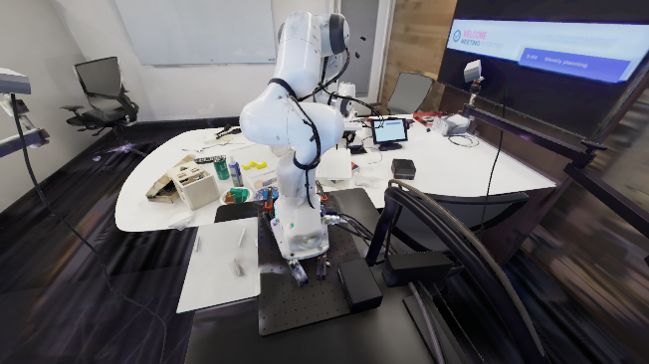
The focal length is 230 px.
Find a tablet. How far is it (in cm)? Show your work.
Pixel: (393, 125)
Opposite edges: (388, 118), (390, 150)
Size in pixels = √((390 − 388)² + (150 − 118)²) = 32 px
Real size ≈ 21.8 cm
Depth = focal length × real size ÷ size in pixels = 230 × 21.8 ÷ 32 = 156.7 cm
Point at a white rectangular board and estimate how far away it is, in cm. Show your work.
Pixel: (218, 279)
Opposite edges: (188, 266), (257, 264)
Size in pixels = √((257 − 188)² + (266 − 264)²) = 69 px
Real size ≈ 19.8 cm
Depth = focal length × real size ÷ size in pixels = 230 × 19.8 ÷ 69 = 66.0 cm
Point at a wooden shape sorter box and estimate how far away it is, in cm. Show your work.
Pixel: (198, 199)
Opposite edges: (178, 191), (213, 175)
Size in pixels = √((213 − 178)² + (191 − 175)²) = 38 px
Real size ≈ 18.5 cm
Depth = focal length × real size ÷ size in pixels = 230 × 18.5 ÷ 38 = 112.0 cm
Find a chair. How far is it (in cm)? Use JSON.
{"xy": [415, 92], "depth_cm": 252.6}
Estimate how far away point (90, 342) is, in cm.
127.6
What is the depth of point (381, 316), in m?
0.58
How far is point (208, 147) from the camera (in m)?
1.57
